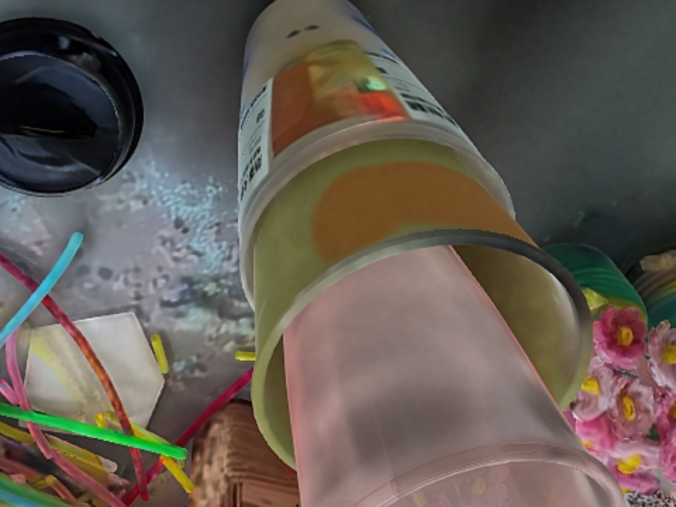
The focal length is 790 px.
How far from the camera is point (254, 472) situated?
0.46 m

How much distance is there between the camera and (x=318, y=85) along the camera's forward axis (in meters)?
0.25

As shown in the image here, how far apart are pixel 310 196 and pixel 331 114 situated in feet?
0.11

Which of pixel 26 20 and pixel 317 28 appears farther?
pixel 26 20

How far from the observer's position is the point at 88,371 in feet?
1.48

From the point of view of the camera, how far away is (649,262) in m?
0.46

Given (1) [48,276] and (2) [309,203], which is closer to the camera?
(2) [309,203]

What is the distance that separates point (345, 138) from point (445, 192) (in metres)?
0.04

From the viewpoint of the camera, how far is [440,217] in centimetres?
18.0

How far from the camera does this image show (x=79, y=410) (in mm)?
465

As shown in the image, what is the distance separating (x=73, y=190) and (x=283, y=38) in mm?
132

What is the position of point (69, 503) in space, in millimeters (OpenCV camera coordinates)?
(-160, 149, 462)

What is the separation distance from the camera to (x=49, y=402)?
458 mm

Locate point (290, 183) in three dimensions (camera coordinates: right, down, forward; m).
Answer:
(-0.013, -0.020, 0.220)

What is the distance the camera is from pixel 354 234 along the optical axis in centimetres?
18.0

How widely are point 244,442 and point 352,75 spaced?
283mm

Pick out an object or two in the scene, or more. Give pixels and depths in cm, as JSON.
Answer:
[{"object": "drink cup", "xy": [297, 99], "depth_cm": 24.6}, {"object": "bent blue pipe cleaner", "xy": [44, 289], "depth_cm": 39.6}, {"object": "green pipe cleaner", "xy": [7, 411], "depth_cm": 43.9}, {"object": "black lid", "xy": [68, 120], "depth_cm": 34.3}]

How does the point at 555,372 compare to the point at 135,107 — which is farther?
the point at 135,107
